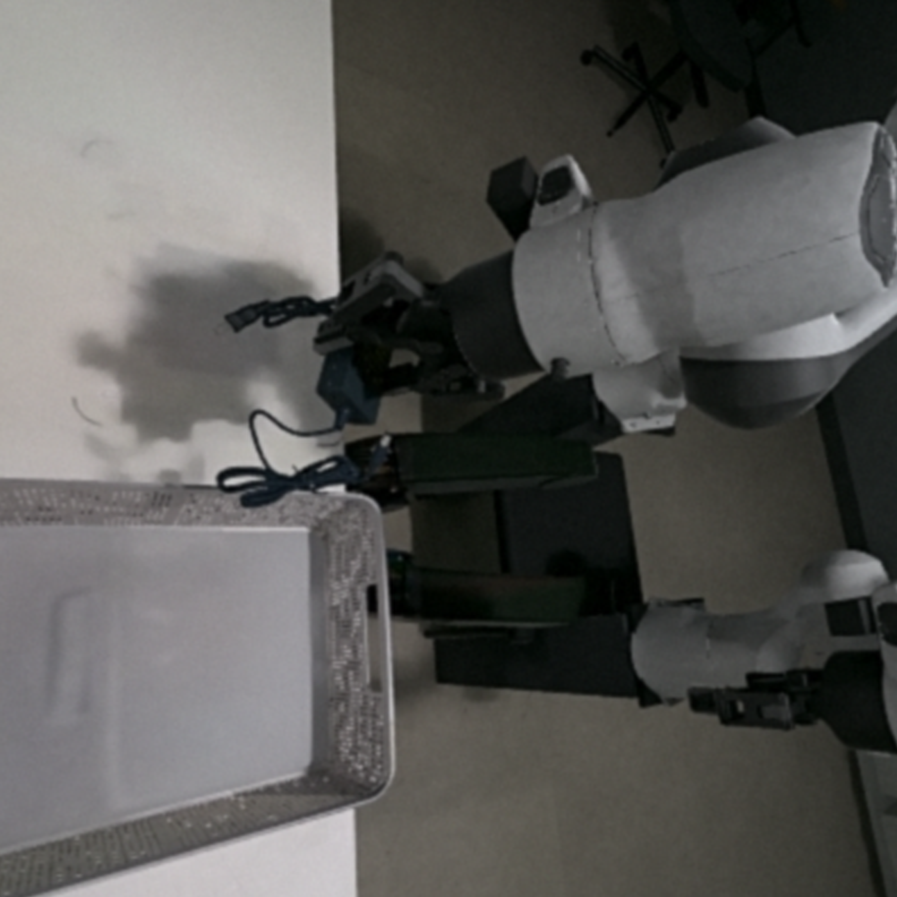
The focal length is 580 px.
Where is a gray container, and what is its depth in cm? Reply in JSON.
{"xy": [139, 716], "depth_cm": 53.4}
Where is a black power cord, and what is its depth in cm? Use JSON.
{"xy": [363, 363], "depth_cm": 41.5}
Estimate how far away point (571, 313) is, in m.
0.300
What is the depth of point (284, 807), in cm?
51.2
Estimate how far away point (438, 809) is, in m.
1.449
